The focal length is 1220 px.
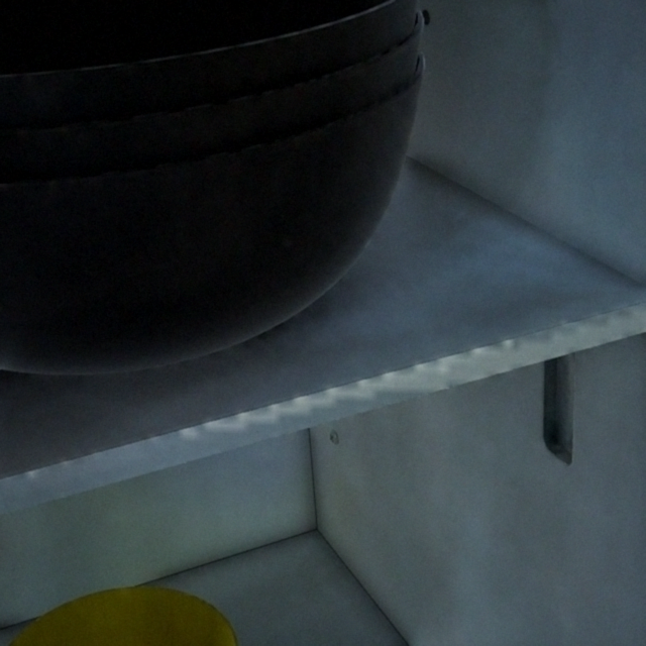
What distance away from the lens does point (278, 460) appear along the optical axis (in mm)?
626

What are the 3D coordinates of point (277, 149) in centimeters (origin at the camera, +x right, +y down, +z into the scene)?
(-1.0, -3.6, 25.3)

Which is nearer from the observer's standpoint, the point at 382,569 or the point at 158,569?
the point at 382,569

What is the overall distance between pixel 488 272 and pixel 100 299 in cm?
12.8

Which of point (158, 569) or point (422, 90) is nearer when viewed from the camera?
point (422, 90)

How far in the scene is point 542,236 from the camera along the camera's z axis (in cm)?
36.7

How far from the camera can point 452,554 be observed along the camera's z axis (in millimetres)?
494

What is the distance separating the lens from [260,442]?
61.8 centimetres

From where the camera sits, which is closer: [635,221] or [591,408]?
[635,221]

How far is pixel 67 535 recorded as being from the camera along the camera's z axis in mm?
591

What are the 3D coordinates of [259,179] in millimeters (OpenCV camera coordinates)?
(-13, -30, 255)

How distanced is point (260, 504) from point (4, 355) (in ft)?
1.206

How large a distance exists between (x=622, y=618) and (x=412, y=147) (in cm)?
17.8

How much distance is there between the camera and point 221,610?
59.8 cm

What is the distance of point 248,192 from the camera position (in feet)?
0.836

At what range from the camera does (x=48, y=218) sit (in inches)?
9.63

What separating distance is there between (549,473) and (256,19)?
0.175 m
